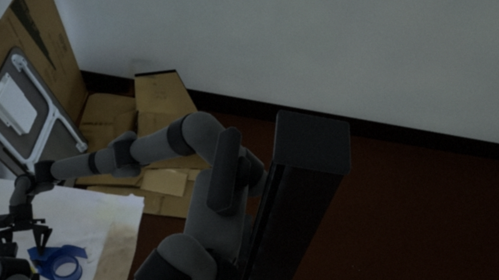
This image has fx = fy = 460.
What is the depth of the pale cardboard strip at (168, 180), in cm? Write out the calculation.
True span ≈ 19.3 cm
Opposite edges: (143, 176), (185, 184)
Apparent span = √((185 - 143)² + (184 - 176)²) = 43 px
Depth = focal length × true span / apparent span = 460 × 19.3 / 43 = 206.5 cm
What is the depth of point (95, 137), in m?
2.218
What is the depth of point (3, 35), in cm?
161.2
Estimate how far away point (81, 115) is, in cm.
229.0
